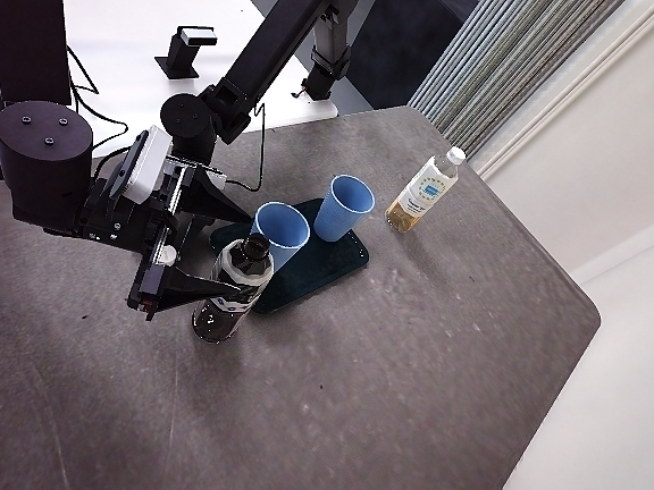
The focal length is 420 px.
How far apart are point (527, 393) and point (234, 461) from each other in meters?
0.556

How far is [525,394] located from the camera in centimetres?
77.5

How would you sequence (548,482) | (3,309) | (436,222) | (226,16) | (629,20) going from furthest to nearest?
(629,20) → (226,16) → (436,222) → (548,482) → (3,309)

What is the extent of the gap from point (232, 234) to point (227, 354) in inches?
7.86

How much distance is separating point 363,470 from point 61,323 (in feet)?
1.400

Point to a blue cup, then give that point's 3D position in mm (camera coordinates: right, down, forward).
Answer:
[341, 200], at (26, -82, 767)

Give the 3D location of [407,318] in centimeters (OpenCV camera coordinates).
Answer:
(14.4, 13.2, 75.5)

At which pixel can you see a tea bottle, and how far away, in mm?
[433,186], 773 mm

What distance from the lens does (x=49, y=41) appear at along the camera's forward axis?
14.47 inches

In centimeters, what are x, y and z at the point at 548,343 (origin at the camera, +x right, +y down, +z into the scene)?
(47.4, 21.0, 88.9)

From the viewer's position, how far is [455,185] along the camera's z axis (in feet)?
3.558

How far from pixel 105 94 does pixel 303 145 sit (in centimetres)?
37.5

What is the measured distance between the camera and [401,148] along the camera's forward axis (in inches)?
42.17

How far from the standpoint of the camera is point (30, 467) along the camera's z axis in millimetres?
429

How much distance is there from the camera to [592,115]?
1.402 meters

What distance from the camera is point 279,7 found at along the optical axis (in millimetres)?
601

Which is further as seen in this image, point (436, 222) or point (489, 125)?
point (489, 125)

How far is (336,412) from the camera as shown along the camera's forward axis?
23.56 inches

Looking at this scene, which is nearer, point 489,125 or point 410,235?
point 410,235
